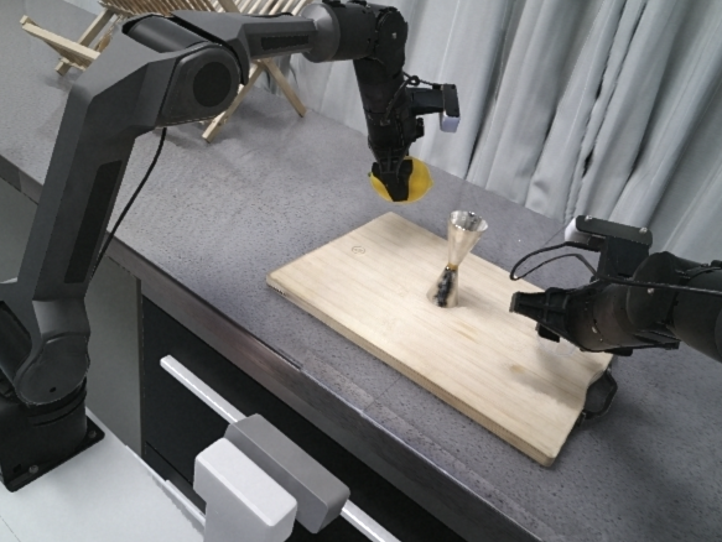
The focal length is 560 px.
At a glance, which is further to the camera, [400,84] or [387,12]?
[400,84]

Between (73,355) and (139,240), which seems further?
(139,240)

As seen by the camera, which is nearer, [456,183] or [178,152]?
[178,152]

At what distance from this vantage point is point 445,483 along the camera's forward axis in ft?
1.71

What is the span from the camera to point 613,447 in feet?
1.91

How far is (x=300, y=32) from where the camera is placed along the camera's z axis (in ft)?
1.74

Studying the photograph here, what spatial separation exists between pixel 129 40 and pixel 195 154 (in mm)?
536

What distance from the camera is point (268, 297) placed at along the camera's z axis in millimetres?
676

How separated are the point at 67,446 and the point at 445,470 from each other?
1.206 ft

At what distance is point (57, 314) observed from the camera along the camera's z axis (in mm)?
472

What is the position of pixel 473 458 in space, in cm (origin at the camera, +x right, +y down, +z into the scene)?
(10.6, 17.7, 53.6)

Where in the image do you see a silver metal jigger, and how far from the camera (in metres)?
[447, 285], 0.685 metres

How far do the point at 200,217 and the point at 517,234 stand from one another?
20.21 inches

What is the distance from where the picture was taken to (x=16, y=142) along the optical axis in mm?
876

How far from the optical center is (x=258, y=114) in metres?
1.18

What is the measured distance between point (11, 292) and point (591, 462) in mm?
561

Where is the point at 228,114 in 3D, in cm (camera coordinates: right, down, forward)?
(-24.2, -28.6, 101.9)

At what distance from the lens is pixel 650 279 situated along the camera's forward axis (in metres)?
0.41
